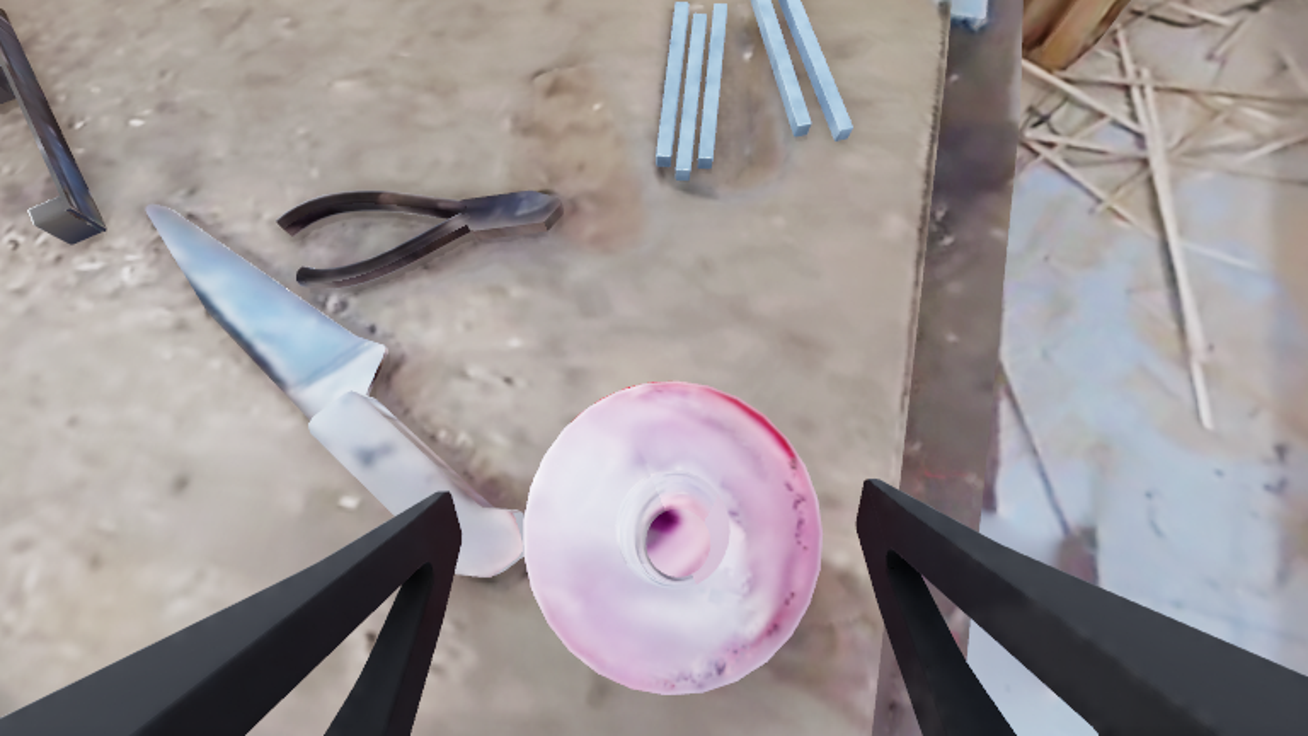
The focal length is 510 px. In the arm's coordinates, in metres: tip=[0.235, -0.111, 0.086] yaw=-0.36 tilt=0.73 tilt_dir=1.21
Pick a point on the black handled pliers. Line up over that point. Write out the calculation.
Black handled pliers: pixel (457, 215)
Going straight down, the gripper lands at: (660, 503)
Error right in the picture ≈ -0.107 m
Error up in the picture ≈ 0.157 m
Picture right, in the arm's axes = (cos(yaw), sin(yaw)) = (cos(-0.36), sin(-0.36)) = (0.936, -0.352)
Picture up, in the arm's axes = (-sin(yaw), cos(yaw)) = (0.352, 0.936)
Move = error right × picture right + error up × picture up = -0.107 × (0.936, -0.352) + 0.157 × (0.352, 0.936) = (-0.045, 0.185) m
Target = tip + move = (0.235, -0.111) + (-0.045, 0.185) = (0.190, 0.074) m
Length of the move = √((-0.045)² + 0.185²) = 0.190 m
Lined up already (within 0.02 m)? 0.190 ≥ 0.02, so no
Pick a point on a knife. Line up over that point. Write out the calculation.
Knife: pixel (251, 297)
Going straight down, the gripper lands at: (660, 503)
Error right in the picture ≈ -0.217 m
Error up in the picture ≈ 0.114 m
Picture right, in the arm's axes = (cos(yaw), sin(yaw)) = (cos(-0.36), sin(-0.36)) = (0.936, -0.352)
Picture up, in the arm's axes = (-sin(yaw), cos(yaw)) = (0.352, 0.936)
Move = error right × picture right + error up × picture up = -0.217 × (0.936, -0.352) + 0.114 × (0.352, 0.936) = (-0.163, 0.183) m
Target = tip + move = (0.235, -0.111) + (-0.163, 0.183) = (0.072, 0.072) m
Length of the move = √((-0.163)² + 0.183²) = 0.245 m
Lined up already (within 0.02 m)? 0.245 ≥ 0.02, so no
